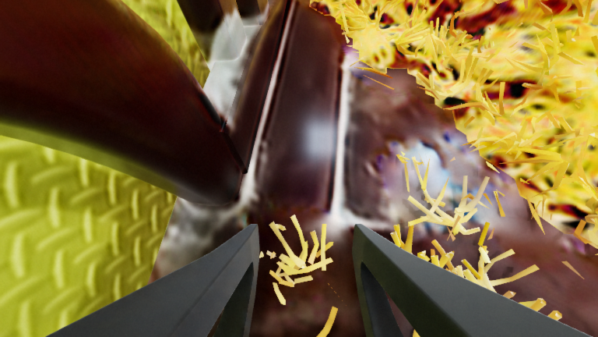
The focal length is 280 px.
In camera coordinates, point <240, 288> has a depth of 9.4 centimetres.
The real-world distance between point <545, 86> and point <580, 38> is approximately 2.3 centimetres.
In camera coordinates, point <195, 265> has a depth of 6.6 centimetres.
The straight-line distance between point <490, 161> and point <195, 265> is 13.3 centimetres.
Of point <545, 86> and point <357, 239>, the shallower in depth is point <357, 239>.
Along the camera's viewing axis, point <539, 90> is 12.5 centimetres out.
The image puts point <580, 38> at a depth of 12.0 centimetres.
